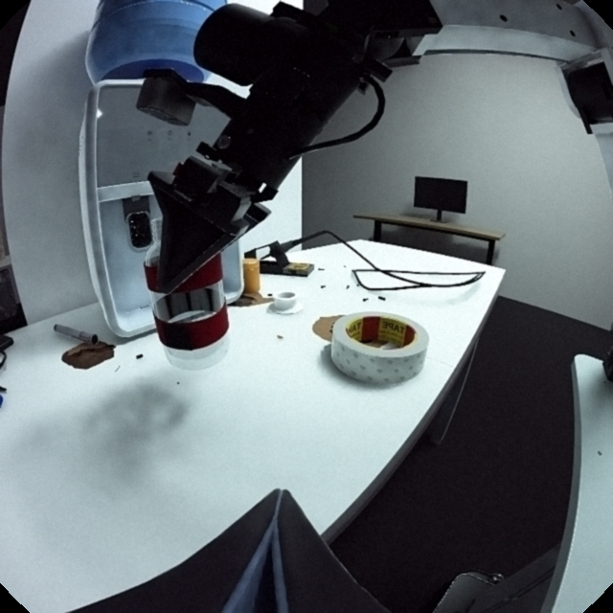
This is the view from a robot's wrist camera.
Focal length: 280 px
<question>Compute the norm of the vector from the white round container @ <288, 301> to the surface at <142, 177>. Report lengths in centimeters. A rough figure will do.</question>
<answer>28</answer>
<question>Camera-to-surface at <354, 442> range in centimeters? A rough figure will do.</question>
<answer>21</answer>
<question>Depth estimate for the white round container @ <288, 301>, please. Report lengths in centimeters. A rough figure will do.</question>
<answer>45</answer>
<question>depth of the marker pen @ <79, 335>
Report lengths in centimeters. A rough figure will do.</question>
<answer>33</answer>
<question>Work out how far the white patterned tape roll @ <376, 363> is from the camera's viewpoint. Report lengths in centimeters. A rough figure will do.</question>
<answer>27</answer>
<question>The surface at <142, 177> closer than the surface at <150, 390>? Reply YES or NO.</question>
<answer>NO</answer>
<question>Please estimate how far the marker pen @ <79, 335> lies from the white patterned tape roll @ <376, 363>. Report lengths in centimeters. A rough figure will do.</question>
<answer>42</answer>
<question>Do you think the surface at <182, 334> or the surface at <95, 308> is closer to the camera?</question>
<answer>surface at <182, 334></answer>
